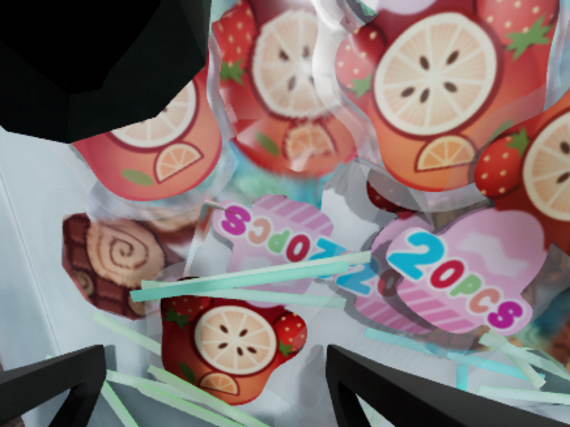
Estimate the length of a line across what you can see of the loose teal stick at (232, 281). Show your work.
Actual size ≈ 7.8 cm
Edges: (130, 296), (347, 266)
Apparent size = √((347 − 130)² + (296 − 266)²) = 219 px
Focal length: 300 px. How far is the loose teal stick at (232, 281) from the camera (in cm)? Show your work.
Distance = focal length × actual size ÷ apparent size = 300 × 7.8 ÷ 219 = 10.7 cm
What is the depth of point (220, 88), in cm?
9.7
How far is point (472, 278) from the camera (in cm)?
9.9
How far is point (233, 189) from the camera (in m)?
0.11
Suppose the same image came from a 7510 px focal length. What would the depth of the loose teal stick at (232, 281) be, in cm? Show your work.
Distance = focal length × actual size ÷ apparent size = 7510 × 7.8 ÷ 219 = 267.5 cm
